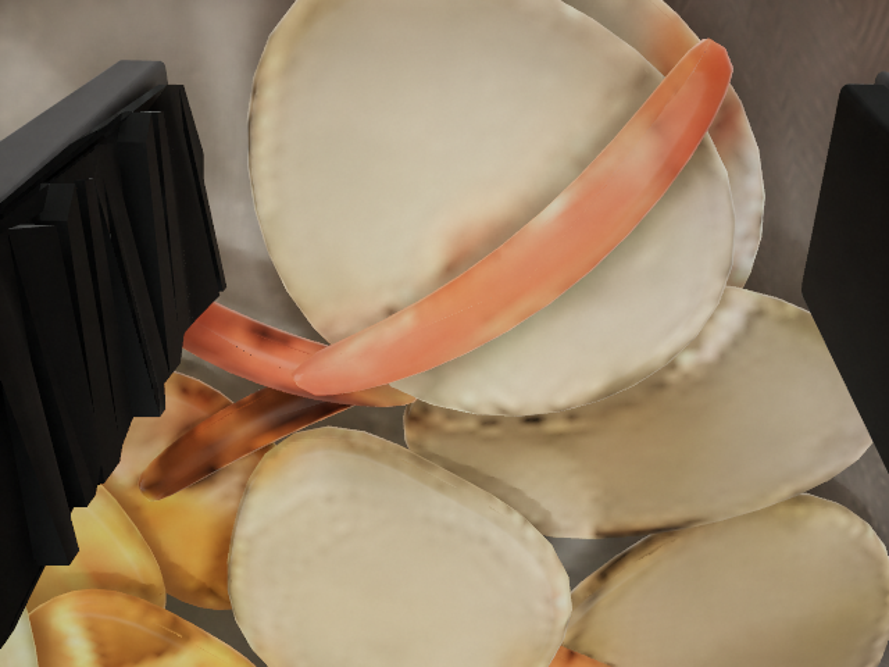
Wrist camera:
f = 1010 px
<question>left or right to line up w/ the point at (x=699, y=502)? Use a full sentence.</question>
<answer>For alignment with the point at (x=699, y=502), the direction of travel is right.</answer>
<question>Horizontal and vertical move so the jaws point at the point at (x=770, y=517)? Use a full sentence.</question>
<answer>Lining the jaws up with the point at (x=770, y=517) requires a translation of 3.3cm right and 4.8cm down.</answer>
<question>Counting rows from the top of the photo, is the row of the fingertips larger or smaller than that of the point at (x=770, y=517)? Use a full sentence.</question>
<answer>The row number is smaller for the fingertips.</answer>
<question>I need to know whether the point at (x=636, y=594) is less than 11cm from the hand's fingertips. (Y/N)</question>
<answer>Y</answer>
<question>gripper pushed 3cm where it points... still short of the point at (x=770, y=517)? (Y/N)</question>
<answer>N</answer>
